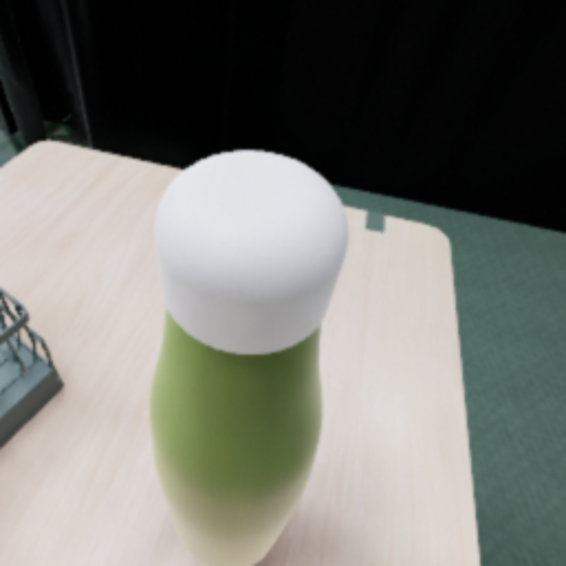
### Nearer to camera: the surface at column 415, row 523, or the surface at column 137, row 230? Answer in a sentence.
The nearer one is the surface at column 415, row 523.

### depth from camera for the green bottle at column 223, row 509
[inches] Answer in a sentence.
It's 5.7 inches away.

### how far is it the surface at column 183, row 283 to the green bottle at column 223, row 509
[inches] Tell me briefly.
Straight line: 4.0 inches.

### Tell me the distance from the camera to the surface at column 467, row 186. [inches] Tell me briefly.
Somewhere near 64.1 inches.

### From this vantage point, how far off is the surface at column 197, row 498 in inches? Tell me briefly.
5.6 inches from the camera.

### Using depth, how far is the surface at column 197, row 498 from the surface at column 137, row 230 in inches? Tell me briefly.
Looks like 14.2 inches.

